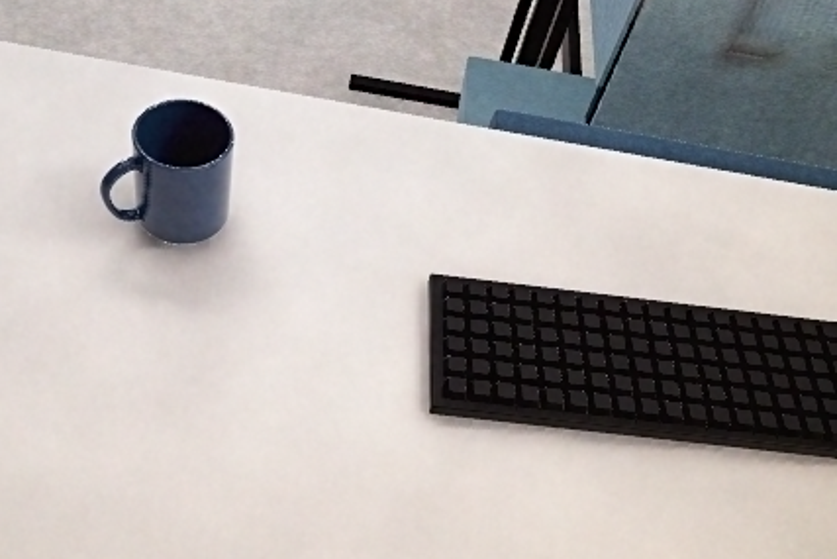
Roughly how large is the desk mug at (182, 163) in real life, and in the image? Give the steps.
Real size ≈ 11.7 cm
Edges: (148, 232), (211, 106)
Size in the image = √((211 − 148)² + (232 − 106)²) = 141 px
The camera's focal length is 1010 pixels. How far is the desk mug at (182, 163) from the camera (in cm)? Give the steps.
Distance = focal length × real size / size in the image = 1010 × 11.7 / 141 = 83.8 cm
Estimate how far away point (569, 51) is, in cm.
159.7
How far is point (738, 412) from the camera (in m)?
0.787
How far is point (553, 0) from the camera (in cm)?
186.6
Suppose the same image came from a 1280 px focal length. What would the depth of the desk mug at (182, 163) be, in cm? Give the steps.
Distance = focal length × real size / size in the image = 1280 × 11.7 / 141 = 106.2 cm
